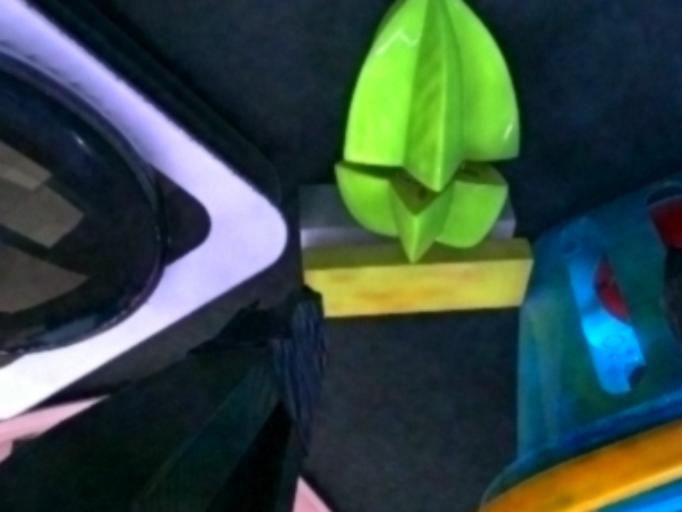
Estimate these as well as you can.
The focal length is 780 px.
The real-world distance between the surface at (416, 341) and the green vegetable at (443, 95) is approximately 6.3 inches.
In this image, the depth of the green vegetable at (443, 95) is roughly 7.9 inches.
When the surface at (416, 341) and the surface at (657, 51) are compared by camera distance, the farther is the surface at (416, 341).
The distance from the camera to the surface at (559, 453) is 7.7 inches.
